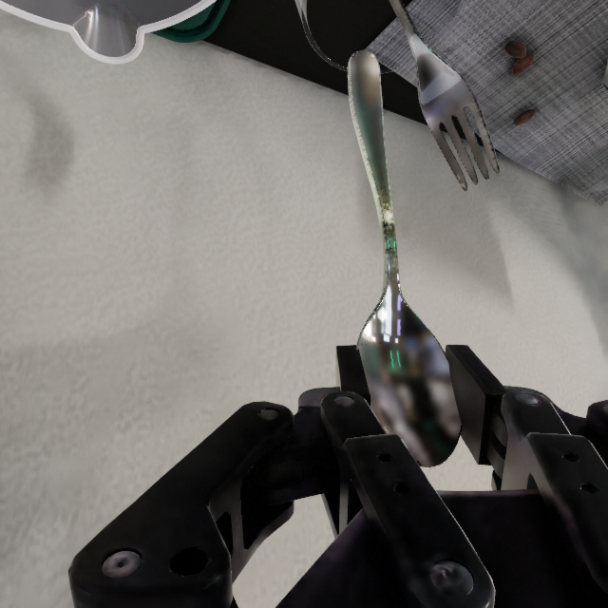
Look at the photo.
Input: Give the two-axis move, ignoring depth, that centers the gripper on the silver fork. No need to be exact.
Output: 0.03 meters right; 0.10 meters up
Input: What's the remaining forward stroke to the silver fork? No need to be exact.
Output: 0.09 meters
